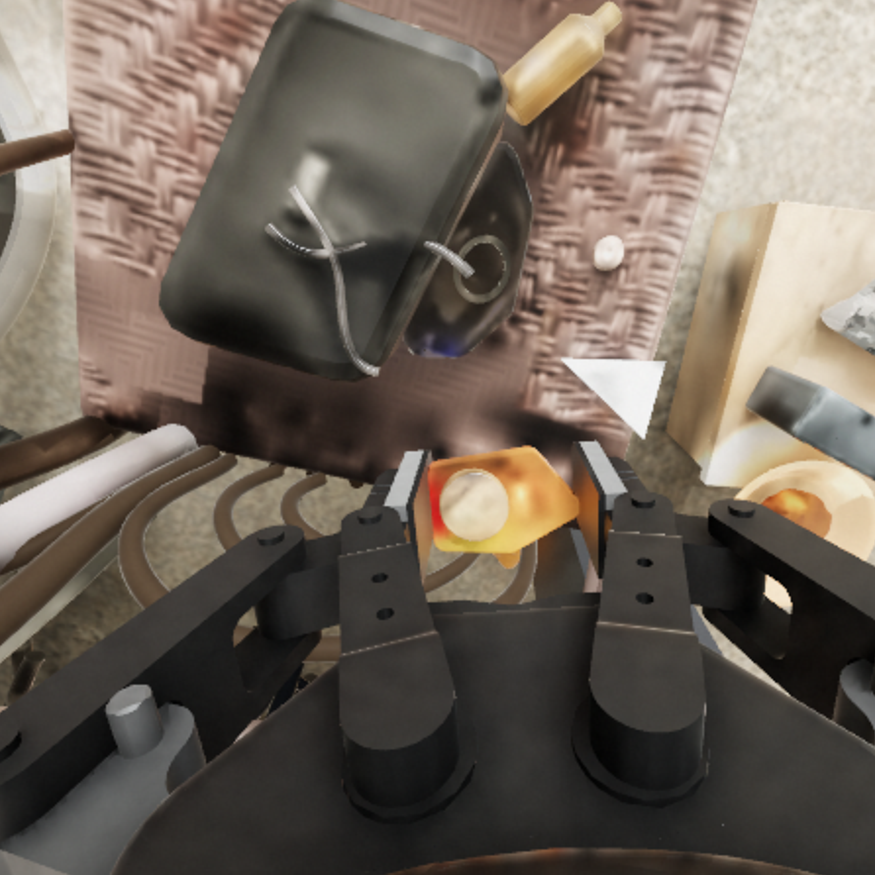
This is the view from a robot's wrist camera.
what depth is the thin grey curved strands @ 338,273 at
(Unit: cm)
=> 34.8
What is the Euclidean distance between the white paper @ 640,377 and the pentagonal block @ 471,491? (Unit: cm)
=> 34.1
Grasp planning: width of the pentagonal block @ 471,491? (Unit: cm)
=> 4.0
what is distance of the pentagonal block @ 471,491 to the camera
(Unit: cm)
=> 14.3
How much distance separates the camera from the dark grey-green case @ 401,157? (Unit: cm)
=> 32.9
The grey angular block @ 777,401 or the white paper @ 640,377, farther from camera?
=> grey angular block
